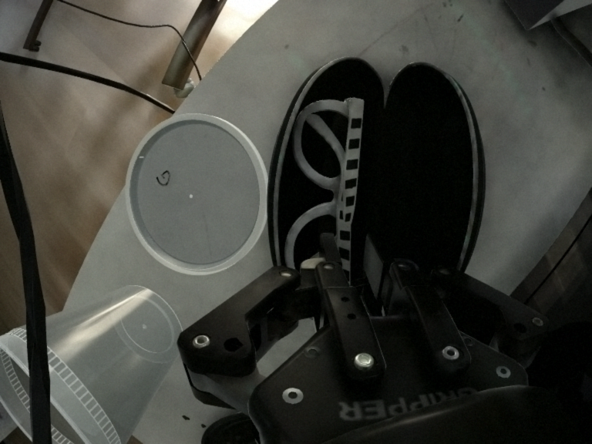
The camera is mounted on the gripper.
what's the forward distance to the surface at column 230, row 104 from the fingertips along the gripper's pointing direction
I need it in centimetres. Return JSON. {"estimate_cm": 6}
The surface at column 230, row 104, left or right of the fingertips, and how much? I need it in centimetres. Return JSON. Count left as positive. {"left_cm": 8}
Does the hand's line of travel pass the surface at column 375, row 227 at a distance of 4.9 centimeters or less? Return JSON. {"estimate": true}
